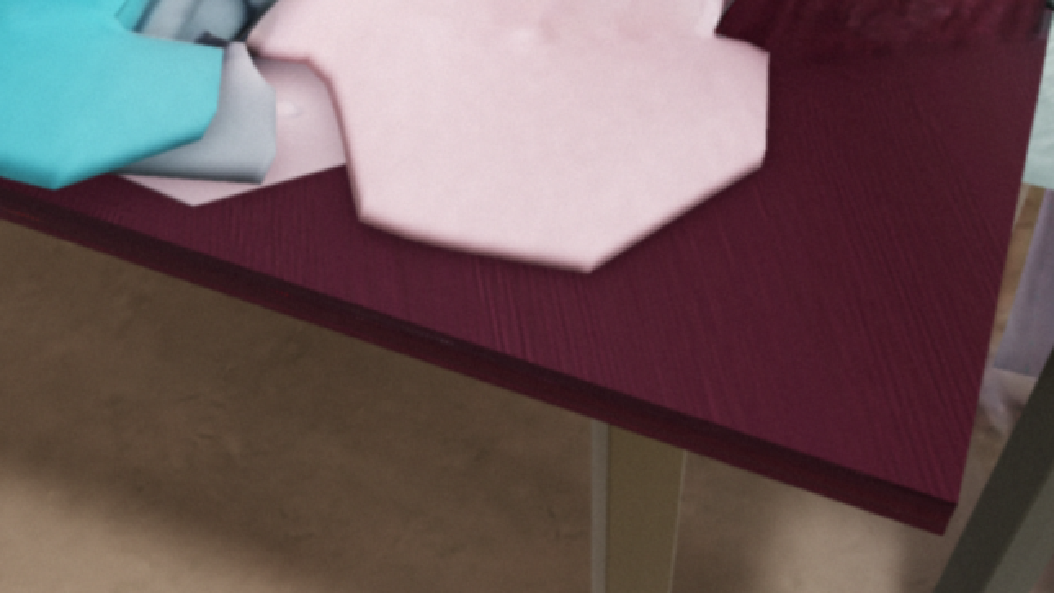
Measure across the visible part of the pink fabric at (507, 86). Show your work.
Physical size ≈ 26.1 cm
Endpoints: (256, 24), (764, 151)
Size in pixels = √((764 - 256)² + (151 - 24)²) = 524 px
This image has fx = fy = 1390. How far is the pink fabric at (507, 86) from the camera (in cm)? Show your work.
Distance from the camera = focal length · physical size / size in pixels = 1390 · 26.1 / 524 = 69.2 cm
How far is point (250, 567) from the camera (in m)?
1.425
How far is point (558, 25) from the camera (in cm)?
70.6
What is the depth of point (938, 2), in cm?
74.7
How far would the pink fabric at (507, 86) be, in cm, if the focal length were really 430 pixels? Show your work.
Distance from the camera = focal length · physical size / size in pixels = 430 · 26.1 / 524 = 21.4 cm
